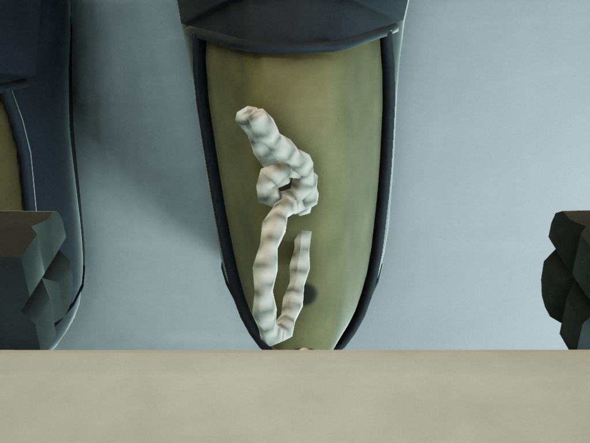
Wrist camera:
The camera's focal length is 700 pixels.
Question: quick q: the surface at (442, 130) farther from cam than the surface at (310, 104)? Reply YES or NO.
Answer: YES

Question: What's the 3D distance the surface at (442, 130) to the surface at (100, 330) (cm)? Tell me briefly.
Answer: That's roughly 17cm.

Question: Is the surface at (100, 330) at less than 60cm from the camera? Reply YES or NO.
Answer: YES

